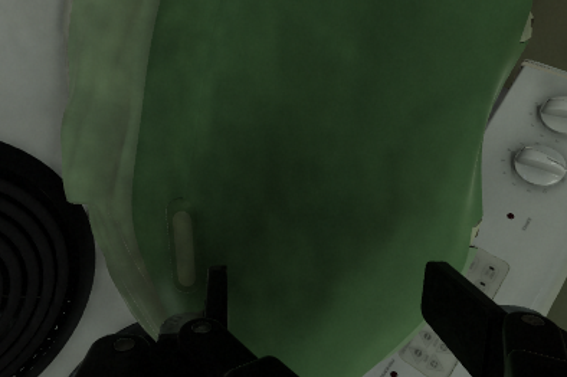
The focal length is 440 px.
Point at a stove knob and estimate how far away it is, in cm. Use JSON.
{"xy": [543, 171], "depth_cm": 49.8}
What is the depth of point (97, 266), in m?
0.39
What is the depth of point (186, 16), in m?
0.15
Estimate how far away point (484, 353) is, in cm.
12.1
